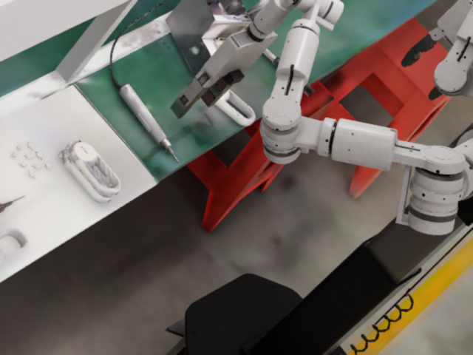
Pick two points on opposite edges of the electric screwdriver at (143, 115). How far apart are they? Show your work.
Actual size: about 23.6 cm
Edges: (121, 84), (177, 162)
Size in the image = sqrt((177 - 121)^2 + (162 - 84)^2) = 96 px
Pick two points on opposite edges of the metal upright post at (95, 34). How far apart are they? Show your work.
Actual size: about 5.4 cm
Edges: (87, 28), (104, 42)
Size in the image = sqrt((104 - 87)^2 + (42 - 28)^2) = 22 px
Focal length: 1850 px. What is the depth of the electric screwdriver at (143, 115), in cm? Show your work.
Depth = focal length * actual size / size in the image = 1850 * 23.6 / 96 = 454.8 cm
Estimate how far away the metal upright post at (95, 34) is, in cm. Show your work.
Depth = focal length * actual size / size in the image = 1850 * 5.4 / 22 = 454.1 cm
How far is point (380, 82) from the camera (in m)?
6.283
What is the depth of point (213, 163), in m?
5.499
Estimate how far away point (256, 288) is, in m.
5.150
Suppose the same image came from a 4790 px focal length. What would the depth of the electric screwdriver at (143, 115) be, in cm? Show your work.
Depth = focal length * actual size / size in the image = 4790 * 23.6 / 96 = 1177.5 cm
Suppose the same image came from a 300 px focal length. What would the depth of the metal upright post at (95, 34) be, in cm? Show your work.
Depth = focal length * actual size / size in the image = 300 * 5.4 / 22 = 73.6 cm
